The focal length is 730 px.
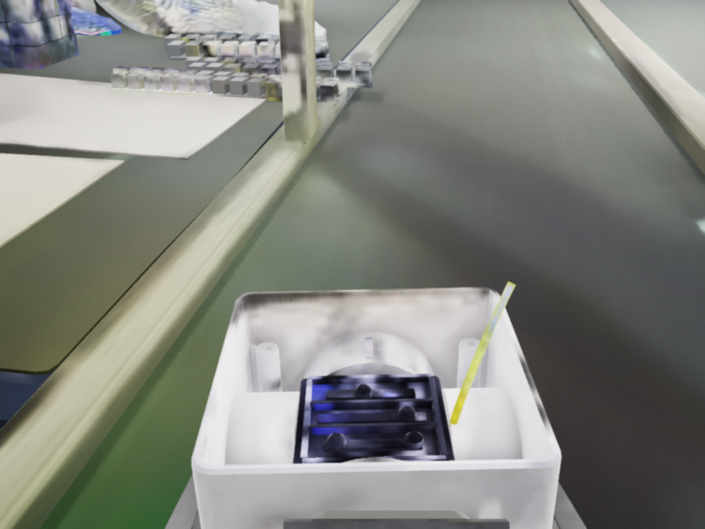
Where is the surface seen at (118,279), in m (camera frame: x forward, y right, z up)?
(0.495, -0.158, -0.010)

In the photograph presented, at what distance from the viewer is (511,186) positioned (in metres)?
0.711

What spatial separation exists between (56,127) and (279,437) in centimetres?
74.0

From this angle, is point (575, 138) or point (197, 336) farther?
point (575, 138)

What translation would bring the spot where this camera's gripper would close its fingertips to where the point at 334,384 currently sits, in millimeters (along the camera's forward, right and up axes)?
(8, -10, 28)

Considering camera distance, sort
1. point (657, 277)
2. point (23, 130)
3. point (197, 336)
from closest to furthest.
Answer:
point (197, 336)
point (657, 277)
point (23, 130)

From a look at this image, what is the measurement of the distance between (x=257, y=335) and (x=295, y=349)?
12 mm

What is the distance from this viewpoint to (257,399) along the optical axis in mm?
192

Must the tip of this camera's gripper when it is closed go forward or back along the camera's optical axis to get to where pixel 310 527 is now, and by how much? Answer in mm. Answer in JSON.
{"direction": "back", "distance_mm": 108}

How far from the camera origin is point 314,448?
0.591 ft

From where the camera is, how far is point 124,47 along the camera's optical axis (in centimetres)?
128.0

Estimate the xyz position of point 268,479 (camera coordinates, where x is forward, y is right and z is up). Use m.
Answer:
(0.148, -0.017, -0.043)

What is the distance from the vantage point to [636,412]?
1.304ft

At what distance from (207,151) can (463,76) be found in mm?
547

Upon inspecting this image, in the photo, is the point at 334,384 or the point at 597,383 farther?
the point at 597,383

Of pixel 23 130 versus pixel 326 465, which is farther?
pixel 23 130

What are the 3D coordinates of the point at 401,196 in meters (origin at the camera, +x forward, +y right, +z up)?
(0.688, 0.045, 0.064)

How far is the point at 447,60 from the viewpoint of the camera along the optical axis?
1.272 meters

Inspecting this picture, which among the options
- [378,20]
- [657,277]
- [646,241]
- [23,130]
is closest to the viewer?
[657,277]

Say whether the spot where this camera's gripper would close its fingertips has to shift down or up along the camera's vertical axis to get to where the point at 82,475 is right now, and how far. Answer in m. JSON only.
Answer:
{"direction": "down", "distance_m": 0.040}

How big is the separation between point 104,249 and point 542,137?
53.2 centimetres

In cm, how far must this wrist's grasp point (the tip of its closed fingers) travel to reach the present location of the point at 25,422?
23.0

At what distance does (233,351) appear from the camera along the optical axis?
0.194m

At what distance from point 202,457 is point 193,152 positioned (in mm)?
618

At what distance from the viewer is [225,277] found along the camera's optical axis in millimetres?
542

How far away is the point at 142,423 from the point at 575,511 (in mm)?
274

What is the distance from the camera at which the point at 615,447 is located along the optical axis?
14.65 inches
